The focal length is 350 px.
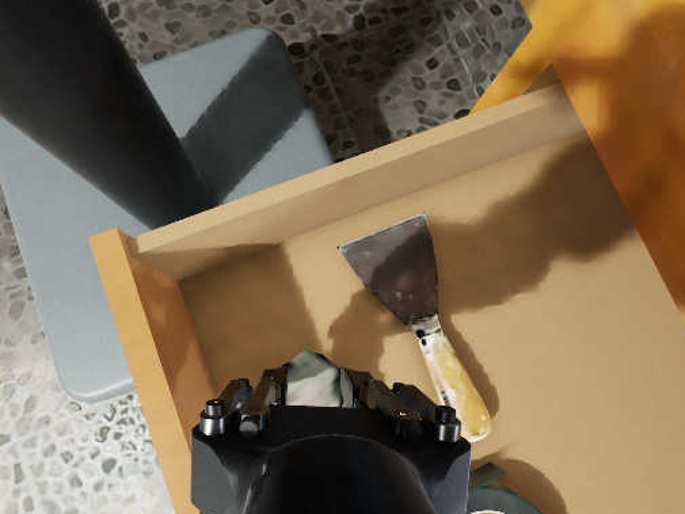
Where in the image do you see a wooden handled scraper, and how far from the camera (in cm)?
(403, 288), 27.7 cm

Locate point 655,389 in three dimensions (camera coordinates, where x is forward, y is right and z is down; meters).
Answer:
(0.289, 0.228, 0.103)

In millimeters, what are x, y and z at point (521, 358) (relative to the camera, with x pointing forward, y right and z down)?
(282, 131, 80)

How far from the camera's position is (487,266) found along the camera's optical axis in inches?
11.66

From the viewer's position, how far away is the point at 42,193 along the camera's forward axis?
22.73 inches

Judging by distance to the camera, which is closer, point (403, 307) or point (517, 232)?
point (403, 307)

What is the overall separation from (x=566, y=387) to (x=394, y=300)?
143mm

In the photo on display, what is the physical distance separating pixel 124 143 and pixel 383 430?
1.221 feet

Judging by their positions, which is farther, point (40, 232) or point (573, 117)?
point (40, 232)

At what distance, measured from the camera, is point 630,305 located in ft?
0.995

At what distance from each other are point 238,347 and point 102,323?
0.437 meters

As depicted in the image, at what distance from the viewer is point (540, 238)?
30.8 centimetres

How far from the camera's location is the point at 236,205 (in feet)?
0.658

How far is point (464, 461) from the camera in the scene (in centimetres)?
11.0

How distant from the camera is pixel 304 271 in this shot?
0.904ft

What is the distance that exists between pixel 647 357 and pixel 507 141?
7.64 inches

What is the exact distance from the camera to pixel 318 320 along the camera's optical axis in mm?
267

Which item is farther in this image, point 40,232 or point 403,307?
point 40,232
